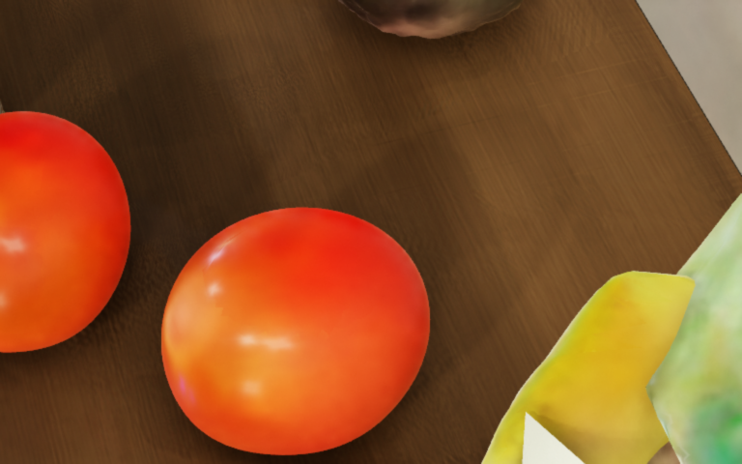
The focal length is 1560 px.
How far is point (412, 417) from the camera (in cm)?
41.0
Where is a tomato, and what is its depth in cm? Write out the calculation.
Pixel: (294, 323)
Endpoints: (161, 331), (429, 331)
Apparent size = 429 - 161 = 268 px
Real size ≈ 6.5 cm
Depth = focal length * real size / apparent size = 1560 * 6.5 / 268 = 37.8 cm
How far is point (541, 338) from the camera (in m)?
0.43
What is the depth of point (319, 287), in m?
0.36
